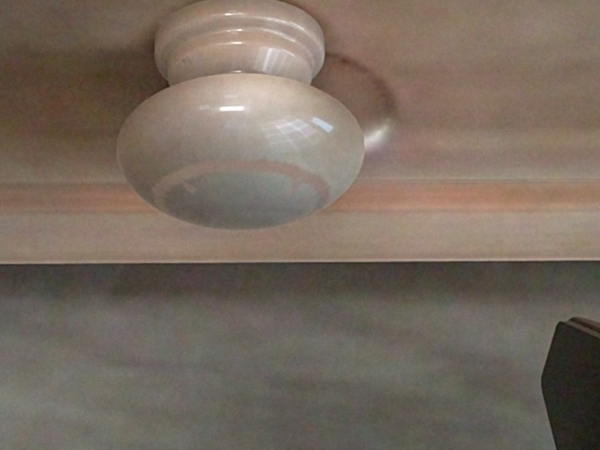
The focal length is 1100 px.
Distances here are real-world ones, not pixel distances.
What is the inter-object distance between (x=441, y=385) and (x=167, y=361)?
0.079m

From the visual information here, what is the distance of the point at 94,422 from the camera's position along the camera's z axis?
307 millimetres

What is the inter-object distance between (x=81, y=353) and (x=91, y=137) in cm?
17.0

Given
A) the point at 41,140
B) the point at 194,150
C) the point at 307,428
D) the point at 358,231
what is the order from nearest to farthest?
the point at 194,150, the point at 41,140, the point at 358,231, the point at 307,428

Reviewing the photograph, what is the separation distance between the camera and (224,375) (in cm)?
31.4

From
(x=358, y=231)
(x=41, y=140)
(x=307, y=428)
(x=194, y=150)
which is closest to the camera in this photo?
(x=194, y=150)

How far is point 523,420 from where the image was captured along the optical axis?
0.314 meters

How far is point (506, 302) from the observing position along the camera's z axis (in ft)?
1.073

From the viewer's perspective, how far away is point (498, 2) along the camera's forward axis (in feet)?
0.413

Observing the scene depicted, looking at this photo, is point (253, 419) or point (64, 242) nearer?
point (64, 242)

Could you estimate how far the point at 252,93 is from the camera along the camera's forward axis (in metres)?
0.114

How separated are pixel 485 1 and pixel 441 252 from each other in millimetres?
83

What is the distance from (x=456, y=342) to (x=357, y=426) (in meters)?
0.038

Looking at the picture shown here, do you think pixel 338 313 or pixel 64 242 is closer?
pixel 64 242

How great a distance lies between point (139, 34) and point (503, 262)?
220 millimetres

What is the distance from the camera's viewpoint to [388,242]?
0.197m

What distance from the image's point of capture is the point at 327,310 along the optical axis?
323mm

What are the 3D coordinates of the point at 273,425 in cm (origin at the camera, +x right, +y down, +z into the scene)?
(-0.8, 5.6, 30.9)

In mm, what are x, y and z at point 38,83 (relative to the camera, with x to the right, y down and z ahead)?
(-34, -18, 140)

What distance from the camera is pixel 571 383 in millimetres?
120

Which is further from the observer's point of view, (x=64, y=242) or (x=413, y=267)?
(x=413, y=267)

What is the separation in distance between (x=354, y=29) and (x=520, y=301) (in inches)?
8.30

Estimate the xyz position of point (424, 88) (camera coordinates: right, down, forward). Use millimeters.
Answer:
(16, -18, 145)
